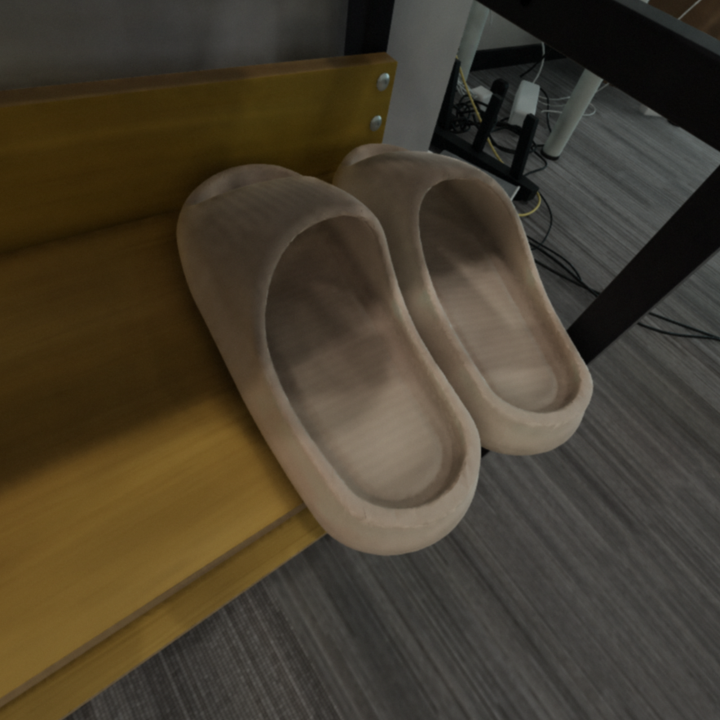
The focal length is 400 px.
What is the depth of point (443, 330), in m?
0.24
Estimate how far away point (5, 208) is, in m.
0.23
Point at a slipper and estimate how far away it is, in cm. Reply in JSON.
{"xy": [282, 237], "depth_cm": 20.0}
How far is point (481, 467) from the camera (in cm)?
57.7
